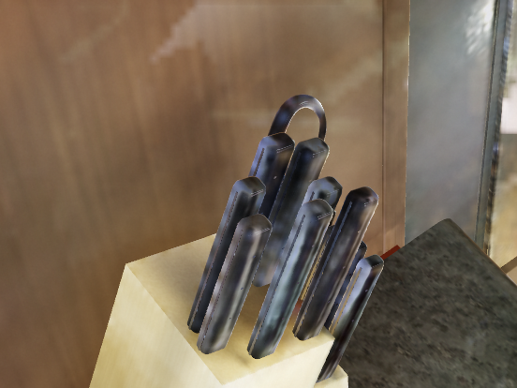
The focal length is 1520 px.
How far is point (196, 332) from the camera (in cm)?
92.5
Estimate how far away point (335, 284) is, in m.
0.91
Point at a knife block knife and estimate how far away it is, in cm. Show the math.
Position in the image: (273, 318)
Opposite edges: (274, 273), (303, 285)
Size in pixels = √((303 − 274)² + (285 − 273)²) = 31 px
True size ≈ 1.9 cm
Distance = focal length × true size ÷ size in pixels = 1520 × 1.9 ÷ 31 = 93.2 cm
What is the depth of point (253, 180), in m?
0.86
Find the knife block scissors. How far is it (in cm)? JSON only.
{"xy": [296, 100], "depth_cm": 92.5}
